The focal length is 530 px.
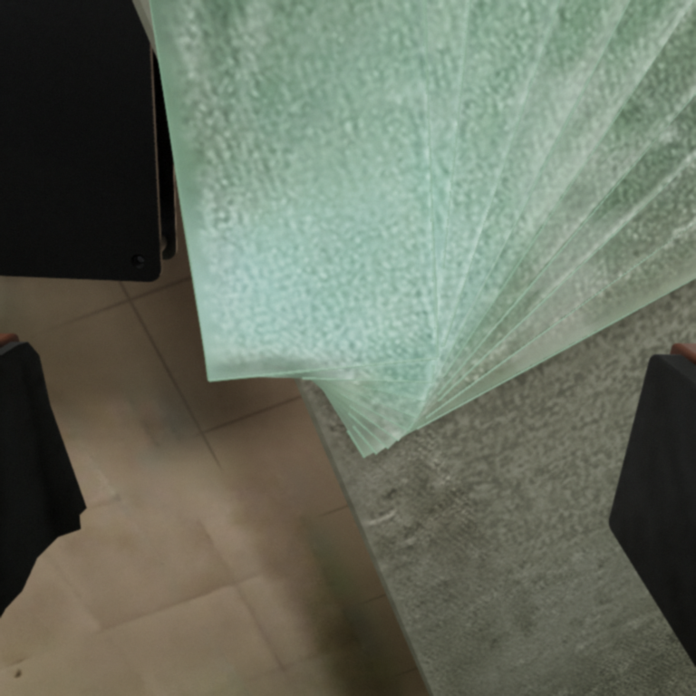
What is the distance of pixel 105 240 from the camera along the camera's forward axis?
46.4 cm

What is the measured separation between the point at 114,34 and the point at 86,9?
0.079ft

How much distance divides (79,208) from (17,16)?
0.142 m

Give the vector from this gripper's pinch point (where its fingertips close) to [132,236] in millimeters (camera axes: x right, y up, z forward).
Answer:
(-190, 110, 400)

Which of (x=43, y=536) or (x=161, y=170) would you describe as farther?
(x=161, y=170)

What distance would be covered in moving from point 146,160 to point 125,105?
0.044 metres

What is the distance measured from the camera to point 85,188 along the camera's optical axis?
1.461 feet

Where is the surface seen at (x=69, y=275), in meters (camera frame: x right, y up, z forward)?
(-0.249, 0.065, 0.470)

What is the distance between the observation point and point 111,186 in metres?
0.448

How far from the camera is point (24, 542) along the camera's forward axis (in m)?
0.061

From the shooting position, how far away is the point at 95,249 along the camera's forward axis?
46.6 centimetres

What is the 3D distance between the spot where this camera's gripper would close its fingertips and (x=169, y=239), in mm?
542

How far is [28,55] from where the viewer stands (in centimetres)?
40.4

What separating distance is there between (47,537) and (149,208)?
0.441 meters

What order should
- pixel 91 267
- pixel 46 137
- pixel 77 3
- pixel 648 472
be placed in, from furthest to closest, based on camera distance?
1. pixel 91 267
2. pixel 46 137
3. pixel 77 3
4. pixel 648 472

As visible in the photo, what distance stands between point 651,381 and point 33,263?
515mm

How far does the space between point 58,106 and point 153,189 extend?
0.300ft

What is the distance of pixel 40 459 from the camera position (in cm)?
6.4

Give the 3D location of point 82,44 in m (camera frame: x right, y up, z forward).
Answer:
(-0.205, 0.235, 0.407)

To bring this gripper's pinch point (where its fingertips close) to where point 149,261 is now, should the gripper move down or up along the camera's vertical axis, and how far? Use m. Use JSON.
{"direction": "up", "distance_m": 0.090}

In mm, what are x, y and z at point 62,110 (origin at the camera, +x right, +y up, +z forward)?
(-229, 191, 421)

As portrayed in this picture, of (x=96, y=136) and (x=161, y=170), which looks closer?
(x=96, y=136)

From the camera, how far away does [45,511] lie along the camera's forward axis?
6.5 centimetres

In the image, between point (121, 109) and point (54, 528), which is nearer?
point (54, 528)

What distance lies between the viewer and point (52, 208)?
1.469 feet

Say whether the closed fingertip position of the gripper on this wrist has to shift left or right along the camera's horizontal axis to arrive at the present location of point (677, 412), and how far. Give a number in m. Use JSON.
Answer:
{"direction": "right", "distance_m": 0.035}

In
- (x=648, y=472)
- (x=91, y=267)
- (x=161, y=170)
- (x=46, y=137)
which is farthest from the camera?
(x=161, y=170)
